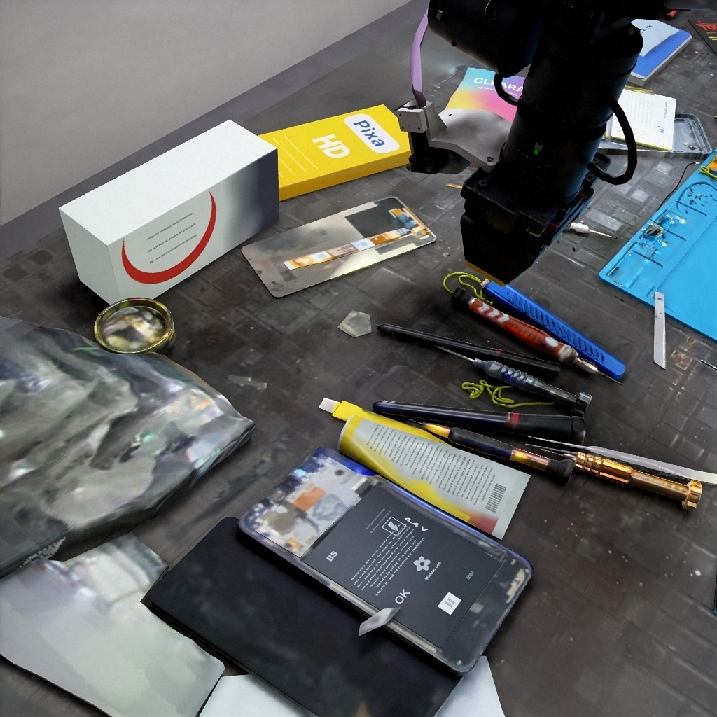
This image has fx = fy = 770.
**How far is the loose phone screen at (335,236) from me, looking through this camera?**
Somewhere near 69.2 cm.

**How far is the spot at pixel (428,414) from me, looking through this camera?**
Somewhere near 56.1 cm.

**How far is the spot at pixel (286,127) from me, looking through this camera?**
Somewhere near 80.4 cm.

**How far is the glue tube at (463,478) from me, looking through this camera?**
Somewhere near 52.8 cm.

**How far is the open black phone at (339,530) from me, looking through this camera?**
Somewhere near 49.0 cm.

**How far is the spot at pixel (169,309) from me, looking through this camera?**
Somewhere near 62.7 cm.

